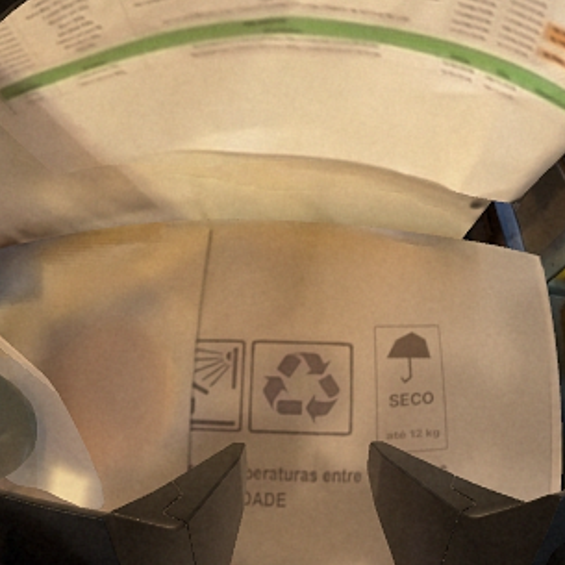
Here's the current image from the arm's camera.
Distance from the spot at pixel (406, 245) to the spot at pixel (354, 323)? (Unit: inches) roughly 2.8 in
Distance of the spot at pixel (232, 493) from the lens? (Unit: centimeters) roughly 7.2 cm
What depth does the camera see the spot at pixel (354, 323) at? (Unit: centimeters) roughly 20.7 cm
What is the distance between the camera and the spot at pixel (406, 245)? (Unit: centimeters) roughly 23.1 cm
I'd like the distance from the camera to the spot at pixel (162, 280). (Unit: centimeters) roughly 22.1 cm
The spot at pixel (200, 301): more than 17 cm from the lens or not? yes
